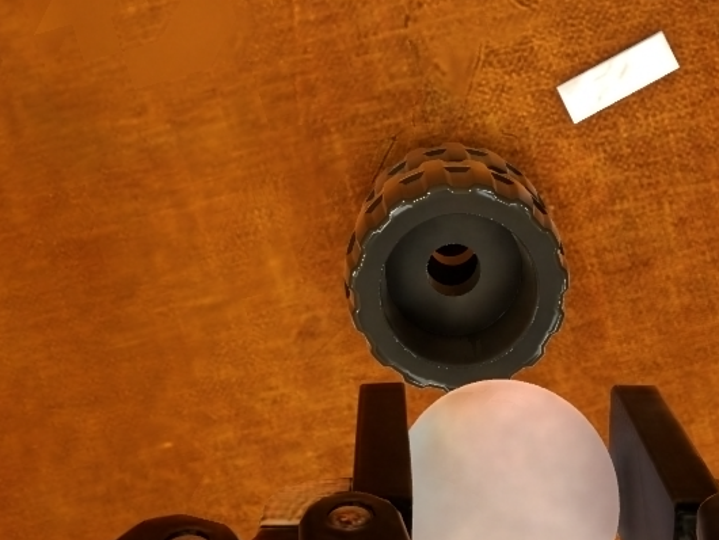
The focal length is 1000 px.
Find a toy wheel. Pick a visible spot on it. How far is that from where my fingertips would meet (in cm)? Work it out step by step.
Where the fingertips would meet: at (500, 443), depth ≈ 16.0 cm
Toy wheel: at (418, 311), depth ≈ 28.1 cm
Ahead = object depth - fingertip depth = 28.1 - 16.0 = 12.1 cm
Right of the fingertips ≈ -1.0 cm
Down from the fingertips ≈ 0.0 cm
Straight-line distance = √(ahead² + right² + down²) = √(12.1² + (-1.0)² + 0.0²) = 12.1 cm
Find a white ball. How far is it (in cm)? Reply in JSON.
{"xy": [551, 510], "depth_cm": 14.0}
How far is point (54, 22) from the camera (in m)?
0.313
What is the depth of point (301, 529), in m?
0.111
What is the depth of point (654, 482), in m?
0.131
